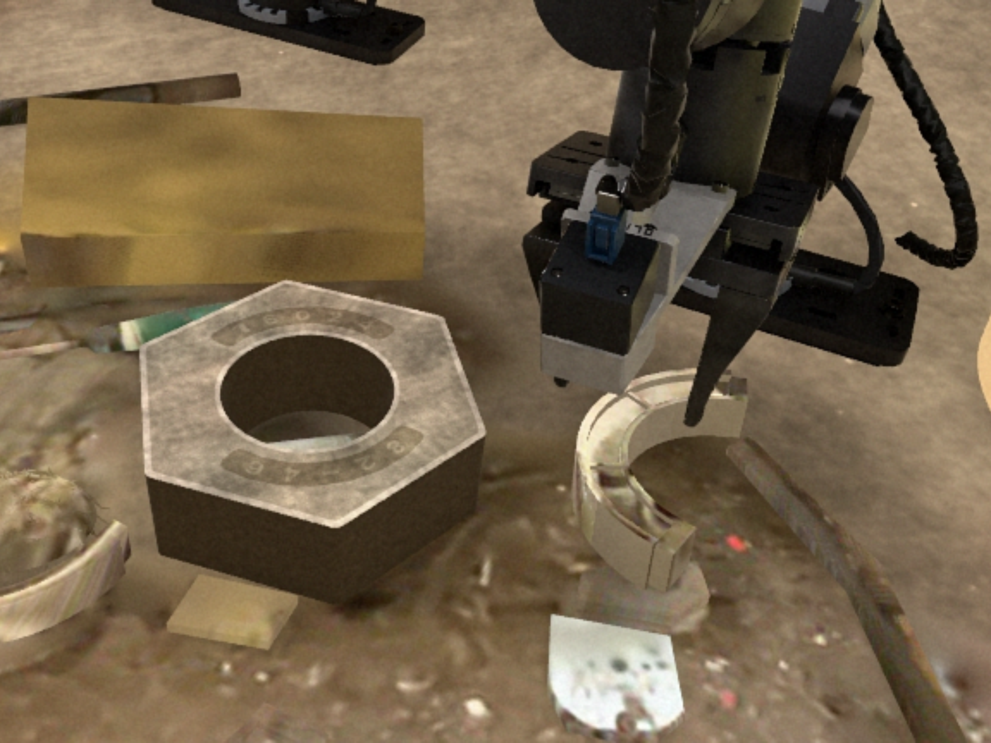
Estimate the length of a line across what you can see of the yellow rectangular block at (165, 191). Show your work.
Physical size: about 20.8 cm
Opposite edges: (22, 191), (424, 191)
Size in pixels = 424 - 22 = 402 px
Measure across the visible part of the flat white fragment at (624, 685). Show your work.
Physical size: about 4.8 cm
Opposite edges: (549, 672), (681, 696)
Size in pixels = sqrt((681 - 549)^2 + (696 - 672)^2) = 134 px
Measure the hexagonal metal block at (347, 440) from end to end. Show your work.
Physical size: about 12.9 cm
Opposite edges: (144, 449), (484, 435)
Size in pixels = sqrt((484 - 144)^2 + (449 - 435)^2) = 340 px
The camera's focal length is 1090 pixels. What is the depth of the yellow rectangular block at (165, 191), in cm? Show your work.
Distance = focal length * physical size / size in pixels = 1090 * 20.8 / 402 = 56.4 cm
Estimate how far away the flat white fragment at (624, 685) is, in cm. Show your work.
Distance = focal length * physical size / size in pixels = 1090 * 4.8 / 134 = 39.0 cm
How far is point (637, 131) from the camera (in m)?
0.392
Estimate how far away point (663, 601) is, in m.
0.419
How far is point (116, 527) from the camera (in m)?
0.385
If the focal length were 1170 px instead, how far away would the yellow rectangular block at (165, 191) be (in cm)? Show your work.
Distance = focal length * physical size / size in pixels = 1170 * 20.8 / 402 = 60.5 cm
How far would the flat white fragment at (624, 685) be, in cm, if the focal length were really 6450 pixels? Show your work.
Distance = focal length * physical size / size in pixels = 6450 * 4.8 / 134 = 231.0 cm
